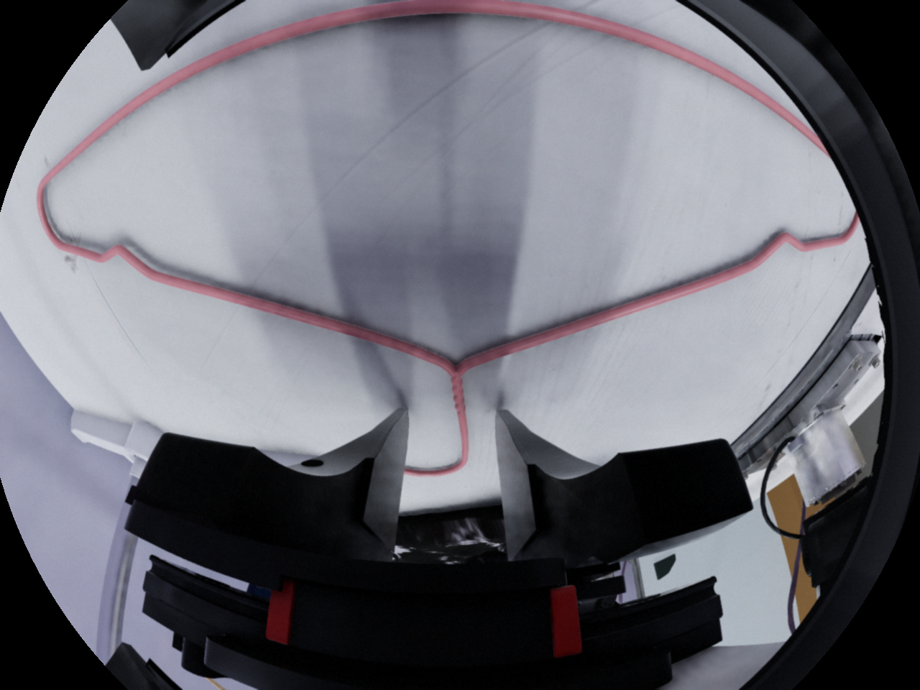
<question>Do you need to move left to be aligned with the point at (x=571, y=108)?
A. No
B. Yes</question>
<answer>A</answer>
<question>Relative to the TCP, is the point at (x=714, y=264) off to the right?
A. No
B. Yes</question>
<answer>B</answer>
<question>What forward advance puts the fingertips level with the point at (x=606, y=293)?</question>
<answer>0.7 centimetres</answer>
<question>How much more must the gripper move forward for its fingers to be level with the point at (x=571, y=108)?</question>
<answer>0.6 centimetres</answer>
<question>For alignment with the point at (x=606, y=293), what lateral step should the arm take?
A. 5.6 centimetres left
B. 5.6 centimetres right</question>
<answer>B</answer>
